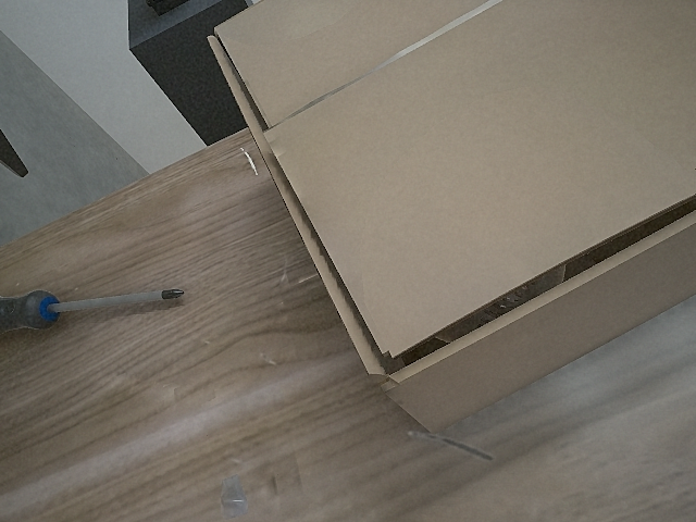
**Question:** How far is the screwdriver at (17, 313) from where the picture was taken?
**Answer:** It's about 302mm away.

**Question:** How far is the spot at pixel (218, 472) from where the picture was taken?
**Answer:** It's about 231mm away.

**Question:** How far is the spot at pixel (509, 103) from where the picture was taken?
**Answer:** It's about 150mm away.

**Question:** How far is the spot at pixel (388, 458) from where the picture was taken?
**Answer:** It's about 209mm away.

